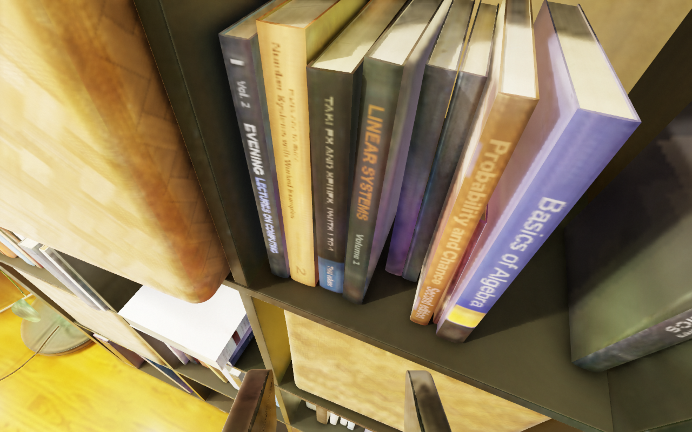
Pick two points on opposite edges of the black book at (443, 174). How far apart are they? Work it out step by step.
True size ≈ 24.8 cm
Opposite edges: (413, 281), (492, 4)
Size in the image = √((492 - 413)² + (281 - 4)²) = 288 px
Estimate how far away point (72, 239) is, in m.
0.304
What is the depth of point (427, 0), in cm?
23.2
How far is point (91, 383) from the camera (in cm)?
125.1
